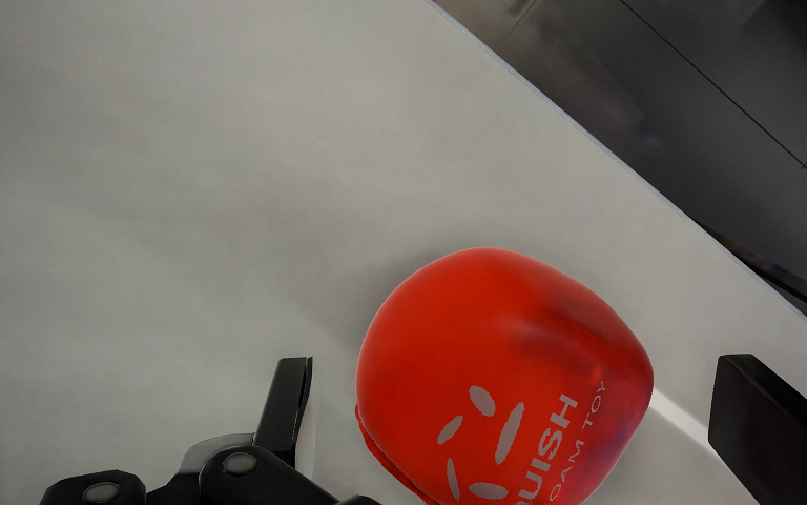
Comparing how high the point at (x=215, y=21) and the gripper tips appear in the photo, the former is higher.
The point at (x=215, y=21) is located 10.1 cm from the end effector's fingertips.
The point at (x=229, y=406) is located 7.1 cm from the end effector's fingertips.
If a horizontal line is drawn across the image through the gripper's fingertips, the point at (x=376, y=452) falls below it.
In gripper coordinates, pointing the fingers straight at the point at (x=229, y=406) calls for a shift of 6.7 cm to the left and 1.7 cm down.
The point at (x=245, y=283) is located 6.5 cm from the end effector's fingertips.
